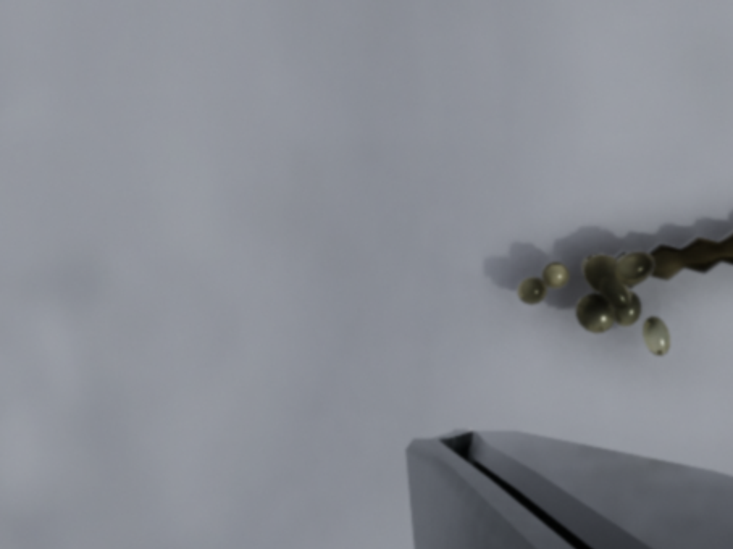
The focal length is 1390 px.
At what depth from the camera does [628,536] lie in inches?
1.27

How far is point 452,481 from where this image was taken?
4.3cm

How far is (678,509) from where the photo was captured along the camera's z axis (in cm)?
3.6

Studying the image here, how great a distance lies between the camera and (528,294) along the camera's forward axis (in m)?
0.128

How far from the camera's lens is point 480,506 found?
0.037 m

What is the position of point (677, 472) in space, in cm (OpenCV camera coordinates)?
(1.0, 0.6, 4.4)

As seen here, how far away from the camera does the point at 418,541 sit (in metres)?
0.054

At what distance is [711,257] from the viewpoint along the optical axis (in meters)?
0.128

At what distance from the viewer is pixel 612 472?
0.145ft

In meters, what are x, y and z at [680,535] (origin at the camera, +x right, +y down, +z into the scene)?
(0.007, 0.006, 0.032)

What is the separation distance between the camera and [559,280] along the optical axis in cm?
12.8
